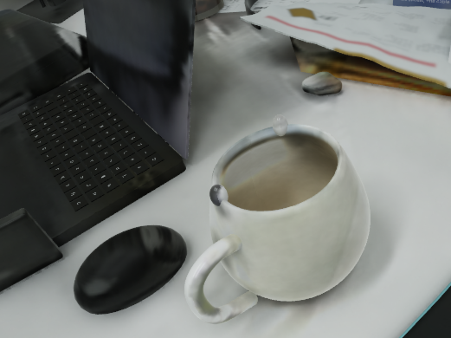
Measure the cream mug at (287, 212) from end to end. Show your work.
Real size ≈ 12.4 cm
Opposite edges: (266, 298), (310, 125)
Size in pixels = √((310 − 266)² + (298 − 125)²) = 179 px
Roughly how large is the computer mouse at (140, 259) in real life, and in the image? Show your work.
Real size ≈ 9.9 cm
Opposite edges: (77, 302), (179, 234)
Size in pixels = √((179 − 77)² + (302 − 234)²) = 123 px
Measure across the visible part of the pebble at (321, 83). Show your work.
Real size ≈ 4.6 cm
Opposite edges: (302, 83), (341, 83)
Size in pixels = 341 − 302 = 39 px
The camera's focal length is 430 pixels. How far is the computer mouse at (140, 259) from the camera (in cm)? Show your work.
Distance = focal length × real size ÷ size in pixels = 430 × 9.9 ÷ 123 = 34.6 cm
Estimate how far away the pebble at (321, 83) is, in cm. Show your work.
Distance = focal length × real size ÷ size in pixels = 430 × 4.6 ÷ 39 = 50.7 cm
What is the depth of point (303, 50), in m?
0.544
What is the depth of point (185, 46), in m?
0.392
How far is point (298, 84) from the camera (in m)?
0.528
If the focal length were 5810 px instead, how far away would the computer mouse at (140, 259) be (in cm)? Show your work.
Distance = focal length × real size ÷ size in pixels = 5810 × 9.9 ÷ 123 = 467.6 cm
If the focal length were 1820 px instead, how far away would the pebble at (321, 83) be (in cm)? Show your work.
Distance = focal length × real size ÷ size in pixels = 1820 × 4.6 ÷ 39 = 214.7 cm
